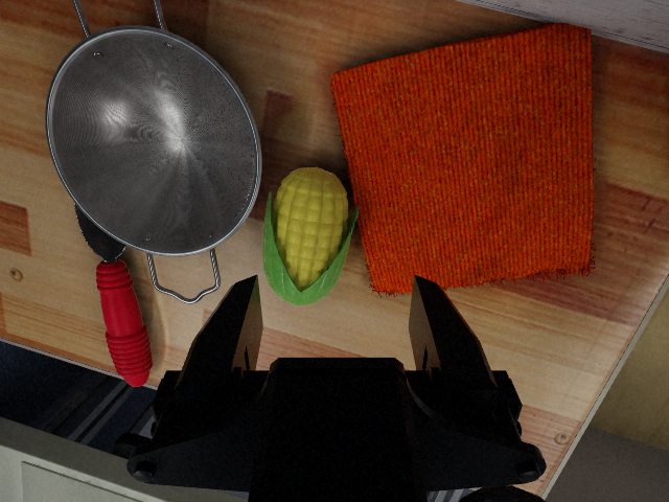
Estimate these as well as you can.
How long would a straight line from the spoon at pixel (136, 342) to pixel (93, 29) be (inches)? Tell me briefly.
My estimate is 6.5in.

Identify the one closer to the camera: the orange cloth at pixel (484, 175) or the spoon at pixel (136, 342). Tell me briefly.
the orange cloth

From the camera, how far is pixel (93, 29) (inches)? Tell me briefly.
8.5in.

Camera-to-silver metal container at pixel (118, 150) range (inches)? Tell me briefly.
8.8in, roughly.

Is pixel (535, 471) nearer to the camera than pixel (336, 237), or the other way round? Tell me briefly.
Going with pixel (535, 471).

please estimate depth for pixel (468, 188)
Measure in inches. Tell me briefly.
8.0in.

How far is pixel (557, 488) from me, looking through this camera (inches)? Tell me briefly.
11.6in.

